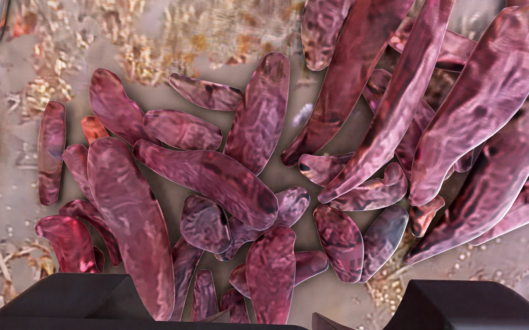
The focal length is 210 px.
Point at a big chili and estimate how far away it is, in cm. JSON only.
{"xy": [134, 196], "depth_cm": 15.0}
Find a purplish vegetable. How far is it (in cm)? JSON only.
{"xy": [327, 28], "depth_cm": 15.0}
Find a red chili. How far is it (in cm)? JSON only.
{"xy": [267, 263], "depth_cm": 14.5}
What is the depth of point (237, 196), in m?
0.139
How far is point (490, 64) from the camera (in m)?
0.127
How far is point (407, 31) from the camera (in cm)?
14.6
